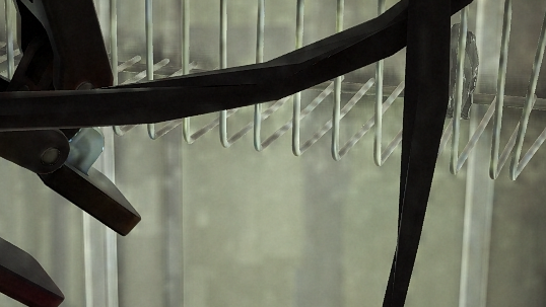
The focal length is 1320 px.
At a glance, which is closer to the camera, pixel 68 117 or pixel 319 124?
pixel 68 117

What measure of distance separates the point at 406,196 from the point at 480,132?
0.30 metres

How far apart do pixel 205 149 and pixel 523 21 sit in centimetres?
15.0

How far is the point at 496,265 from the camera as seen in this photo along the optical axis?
1.848 feet

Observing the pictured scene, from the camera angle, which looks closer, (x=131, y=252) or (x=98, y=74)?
(x=98, y=74)

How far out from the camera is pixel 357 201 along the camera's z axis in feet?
1.87

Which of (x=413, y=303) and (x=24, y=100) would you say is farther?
(x=413, y=303)

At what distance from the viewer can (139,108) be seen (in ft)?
0.55

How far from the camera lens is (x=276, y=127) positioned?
57.1 cm

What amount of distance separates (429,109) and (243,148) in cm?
41.5

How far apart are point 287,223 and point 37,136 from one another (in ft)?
0.91

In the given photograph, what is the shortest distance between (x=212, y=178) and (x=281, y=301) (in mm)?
64

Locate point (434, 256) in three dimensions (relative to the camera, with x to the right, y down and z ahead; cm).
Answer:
(6.9, 4.4, 56.6)

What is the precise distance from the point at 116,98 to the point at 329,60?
1.10 inches

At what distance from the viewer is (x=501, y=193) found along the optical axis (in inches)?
21.77

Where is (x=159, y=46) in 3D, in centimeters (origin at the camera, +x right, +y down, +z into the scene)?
(-5.0, -4.7, 58.2)

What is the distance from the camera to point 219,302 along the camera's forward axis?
0.61 meters

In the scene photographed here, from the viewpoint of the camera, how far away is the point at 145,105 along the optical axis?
0.17 m

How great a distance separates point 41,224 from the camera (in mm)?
618

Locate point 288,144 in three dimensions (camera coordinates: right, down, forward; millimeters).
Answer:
(7, -4, 572)

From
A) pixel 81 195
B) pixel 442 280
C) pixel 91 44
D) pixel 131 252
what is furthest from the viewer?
pixel 131 252

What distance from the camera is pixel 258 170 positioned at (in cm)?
58.0

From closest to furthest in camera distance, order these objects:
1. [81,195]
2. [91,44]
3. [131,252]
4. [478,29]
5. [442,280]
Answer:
1. [91,44]
2. [81,195]
3. [478,29]
4. [442,280]
5. [131,252]
